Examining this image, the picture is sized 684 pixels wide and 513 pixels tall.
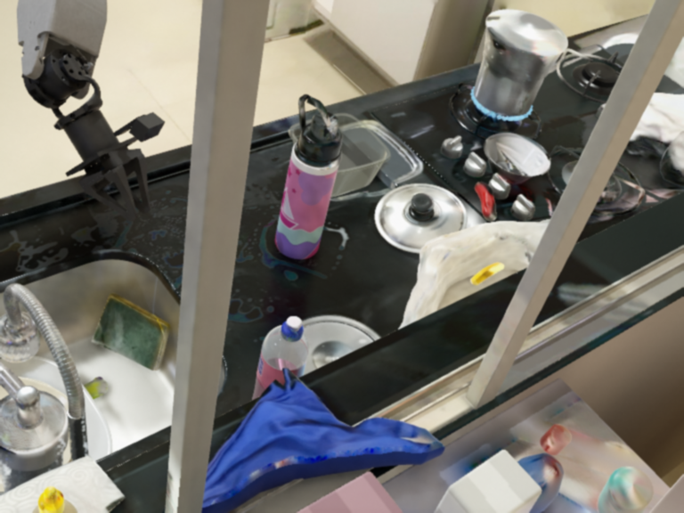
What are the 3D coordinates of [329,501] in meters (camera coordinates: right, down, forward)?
(-0.010, 0.205, 0.720)

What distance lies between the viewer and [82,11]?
1191mm

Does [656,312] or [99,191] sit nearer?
[656,312]

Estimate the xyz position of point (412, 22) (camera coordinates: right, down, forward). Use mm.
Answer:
(243, -802, 2952)

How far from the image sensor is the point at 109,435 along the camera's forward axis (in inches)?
48.56

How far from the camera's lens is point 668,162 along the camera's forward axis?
165.9cm

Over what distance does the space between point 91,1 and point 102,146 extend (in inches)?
8.19

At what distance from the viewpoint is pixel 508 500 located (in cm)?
73.8

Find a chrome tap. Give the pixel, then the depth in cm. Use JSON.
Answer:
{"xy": [27, 343], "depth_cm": 101.0}

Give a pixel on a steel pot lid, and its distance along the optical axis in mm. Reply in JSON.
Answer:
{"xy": [420, 215], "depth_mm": 1435}

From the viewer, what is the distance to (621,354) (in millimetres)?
1087

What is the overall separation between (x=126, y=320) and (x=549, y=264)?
0.801 m

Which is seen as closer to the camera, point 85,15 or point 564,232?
point 564,232

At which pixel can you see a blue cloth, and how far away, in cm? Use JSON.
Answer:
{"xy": [277, 457], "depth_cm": 77.2}

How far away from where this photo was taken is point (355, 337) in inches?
50.15

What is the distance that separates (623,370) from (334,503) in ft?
1.921

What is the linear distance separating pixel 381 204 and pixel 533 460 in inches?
27.90

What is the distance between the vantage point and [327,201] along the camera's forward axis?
129.7 cm

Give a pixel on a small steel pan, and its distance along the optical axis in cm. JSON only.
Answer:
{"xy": [516, 164], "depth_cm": 160.6}

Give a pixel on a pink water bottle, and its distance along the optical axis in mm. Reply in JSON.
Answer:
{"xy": [305, 183], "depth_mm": 1254}

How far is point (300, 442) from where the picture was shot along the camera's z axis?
79.8cm

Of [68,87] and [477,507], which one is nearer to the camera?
[477,507]
